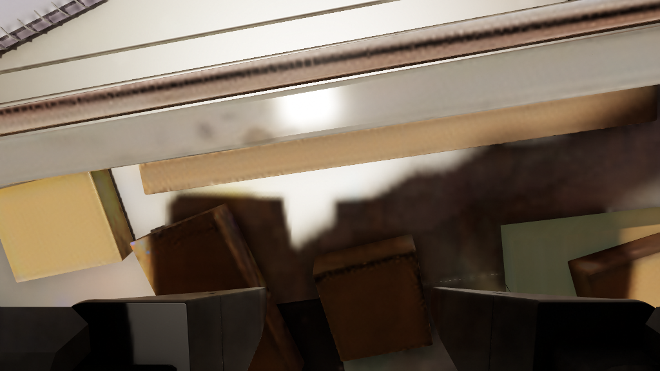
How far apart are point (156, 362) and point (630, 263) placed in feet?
0.577

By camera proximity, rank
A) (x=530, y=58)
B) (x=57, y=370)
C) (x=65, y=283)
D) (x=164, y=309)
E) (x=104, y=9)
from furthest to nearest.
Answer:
(x=65, y=283) > (x=104, y=9) > (x=530, y=58) > (x=164, y=309) > (x=57, y=370)

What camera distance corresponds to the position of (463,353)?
0.458ft

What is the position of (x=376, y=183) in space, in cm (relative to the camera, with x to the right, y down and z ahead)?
(2.1, -0.1, 20.5)

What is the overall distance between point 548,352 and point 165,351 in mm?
87

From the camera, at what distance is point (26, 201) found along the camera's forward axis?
19.6 cm

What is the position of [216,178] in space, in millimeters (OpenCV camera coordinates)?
(-48, -3, 189)

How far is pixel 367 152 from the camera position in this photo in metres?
0.184

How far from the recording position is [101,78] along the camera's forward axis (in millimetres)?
206

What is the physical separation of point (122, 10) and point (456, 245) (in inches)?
7.17

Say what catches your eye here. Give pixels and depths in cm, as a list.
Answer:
- metal rip fence [573, 74]: 14.4 cm
- small wood block [394, 314]: 20.1 cm

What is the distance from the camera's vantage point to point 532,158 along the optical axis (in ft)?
0.656

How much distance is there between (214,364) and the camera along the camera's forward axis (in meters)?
0.117

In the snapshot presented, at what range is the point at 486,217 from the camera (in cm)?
20.6

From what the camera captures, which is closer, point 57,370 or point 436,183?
point 57,370

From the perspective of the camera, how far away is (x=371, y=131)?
18.2 cm

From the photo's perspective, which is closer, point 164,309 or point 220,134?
point 164,309

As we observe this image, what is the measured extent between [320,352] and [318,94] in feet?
0.450
